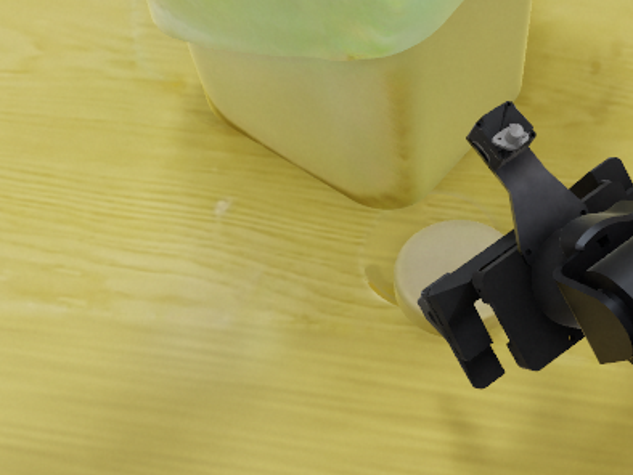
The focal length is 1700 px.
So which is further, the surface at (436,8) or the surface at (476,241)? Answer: surface at (476,241)
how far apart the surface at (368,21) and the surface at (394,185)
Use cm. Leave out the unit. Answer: 19.8
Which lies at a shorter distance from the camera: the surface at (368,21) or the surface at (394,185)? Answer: surface at (368,21)
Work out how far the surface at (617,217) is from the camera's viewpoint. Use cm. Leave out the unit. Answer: 89.5
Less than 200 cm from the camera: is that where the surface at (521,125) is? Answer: Yes.
